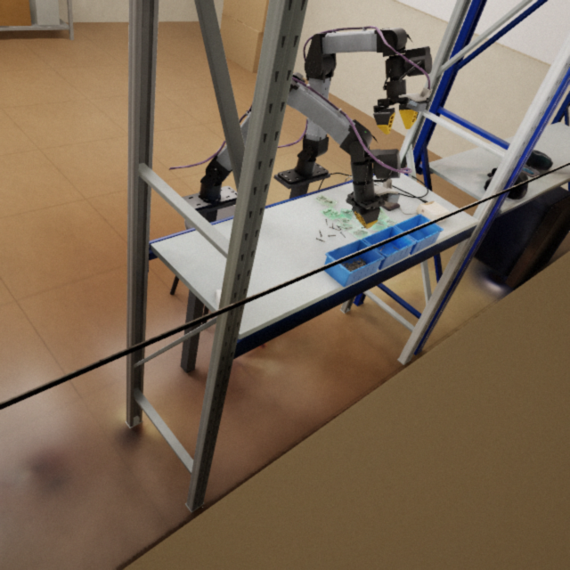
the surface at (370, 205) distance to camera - 4.5 feet.
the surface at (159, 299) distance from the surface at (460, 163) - 4.8 feet.
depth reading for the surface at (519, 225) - 9.5 feet.
